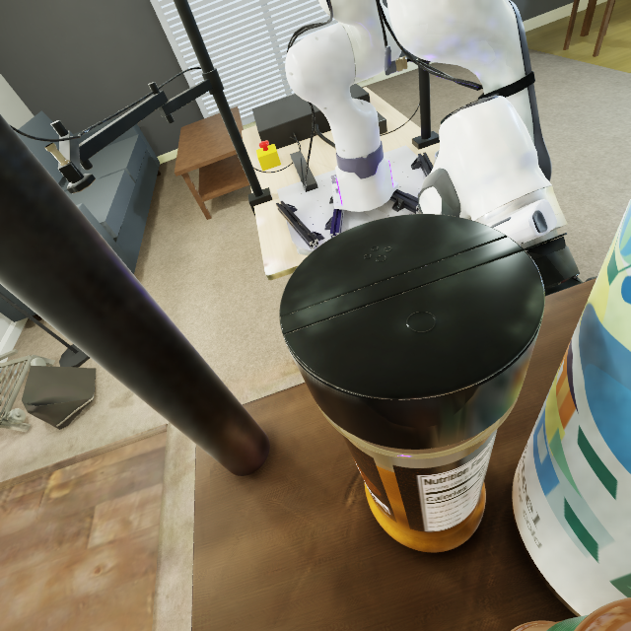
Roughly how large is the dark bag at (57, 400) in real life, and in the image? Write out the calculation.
True size ≈ 32.4 cm
Opposite edges: (57, 427), (59, 366)
Apparent size = √((59 - 57)² + (427 - 366)²) = 61 px
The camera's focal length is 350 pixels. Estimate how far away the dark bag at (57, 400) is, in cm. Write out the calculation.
Depth = focal length · true size / apparent size = 350 · 32.4 / 61 = 185.9 cm
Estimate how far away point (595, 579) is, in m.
0.094
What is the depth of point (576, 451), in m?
0.080
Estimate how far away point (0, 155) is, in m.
0.080
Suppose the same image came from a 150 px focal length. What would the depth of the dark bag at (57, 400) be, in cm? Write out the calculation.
Depth = focal length · true size / apparent size = 150 · 32.4 / 61 = 79.7 cm
